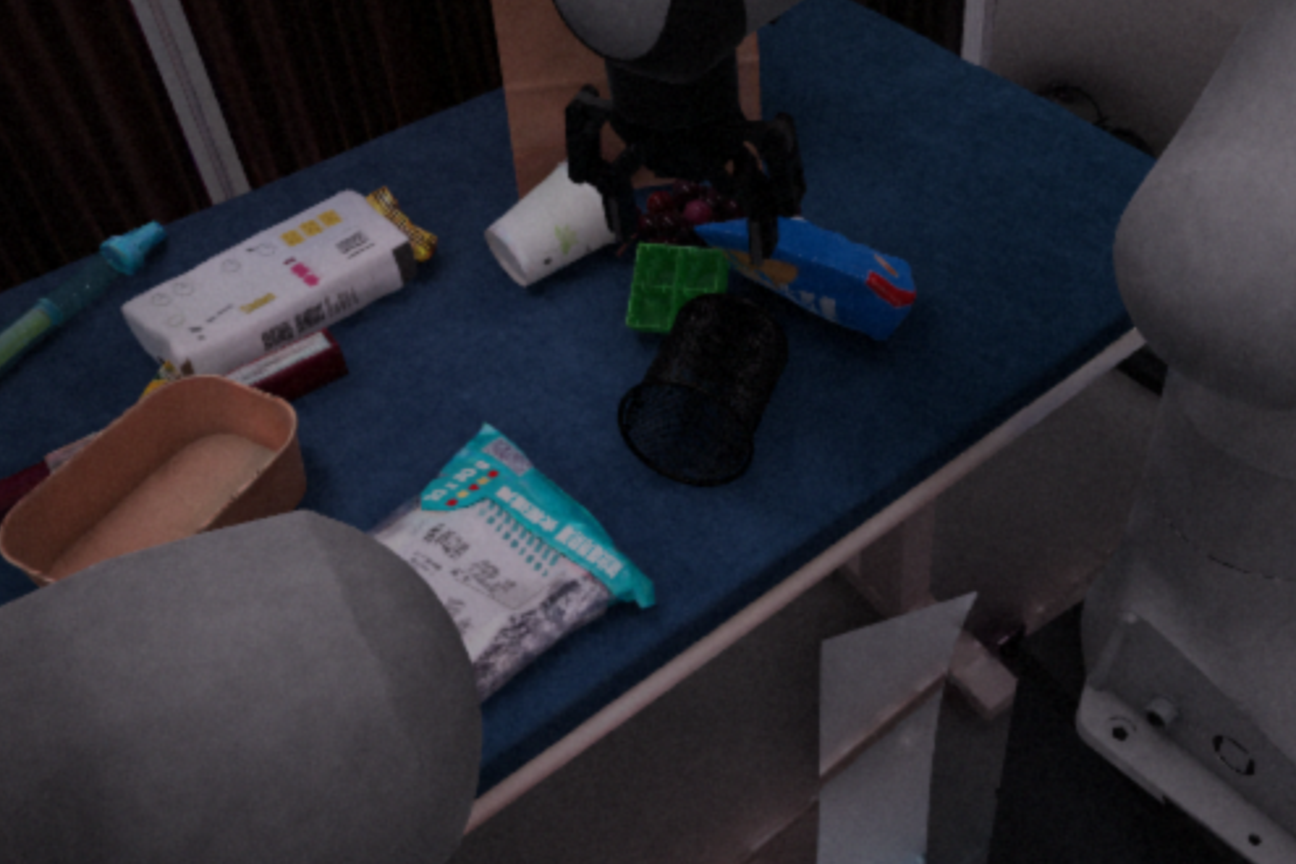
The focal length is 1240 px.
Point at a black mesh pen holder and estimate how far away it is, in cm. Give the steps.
Location: (710, 320)
Edges: (657, 356), (759, 422)
Span in the image = √((759 − 657)² + (422 − 356)²) = 121 px
True span ≈ 7.7 cm
Distance = focal length × true span ÷ span in the image = 1240 × 7.7 ÷ 121 = 78.9 cm
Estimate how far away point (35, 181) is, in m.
1.113
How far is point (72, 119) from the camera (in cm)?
108.4
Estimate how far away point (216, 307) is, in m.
0.884
